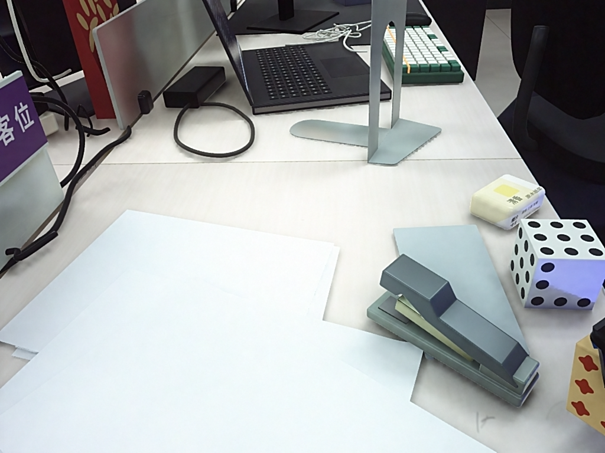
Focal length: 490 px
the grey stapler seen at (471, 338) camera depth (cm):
35
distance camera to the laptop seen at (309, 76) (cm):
91
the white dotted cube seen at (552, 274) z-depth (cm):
40
